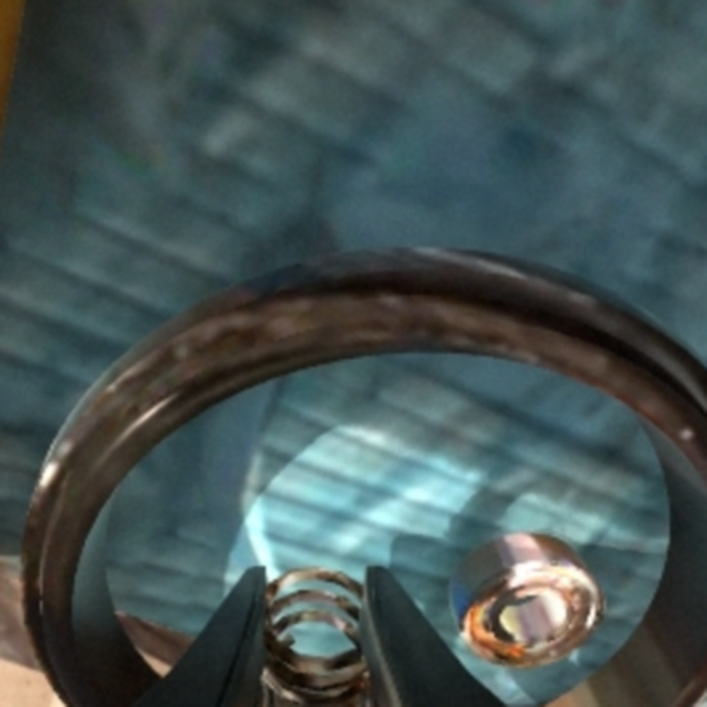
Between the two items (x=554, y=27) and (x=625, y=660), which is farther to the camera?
(x=625, y=660)

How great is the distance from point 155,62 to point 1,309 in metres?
0.053

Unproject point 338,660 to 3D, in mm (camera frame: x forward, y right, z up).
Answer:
(73, -2, -44)

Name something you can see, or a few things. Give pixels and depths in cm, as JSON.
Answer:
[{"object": "black ring", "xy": [296, 330], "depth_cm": 8.4}, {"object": "small metal spring", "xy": [283, 673], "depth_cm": 7.6}, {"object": "small steel bearing", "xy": [554, 578], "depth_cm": 12.0}]

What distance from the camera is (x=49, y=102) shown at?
9.1 cm

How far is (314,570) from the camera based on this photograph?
0.090 m

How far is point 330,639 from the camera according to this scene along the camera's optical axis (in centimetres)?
13.6

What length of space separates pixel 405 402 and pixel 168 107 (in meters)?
0.069

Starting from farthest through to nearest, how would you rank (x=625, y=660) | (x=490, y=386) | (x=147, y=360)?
(x=625, y=660) > (x=490, y=386) > (x=147, y=360)

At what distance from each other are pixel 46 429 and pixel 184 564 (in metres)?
0.045

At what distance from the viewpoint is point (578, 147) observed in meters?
0.101

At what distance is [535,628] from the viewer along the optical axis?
0.127 m

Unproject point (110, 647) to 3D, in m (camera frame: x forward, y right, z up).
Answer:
(0.117, -0.058, -0.070)

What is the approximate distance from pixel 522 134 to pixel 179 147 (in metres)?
0.058

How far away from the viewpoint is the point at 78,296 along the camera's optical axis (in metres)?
0.102

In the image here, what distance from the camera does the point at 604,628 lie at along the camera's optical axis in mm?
141

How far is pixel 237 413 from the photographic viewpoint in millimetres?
113

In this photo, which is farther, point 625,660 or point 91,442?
point 625,660
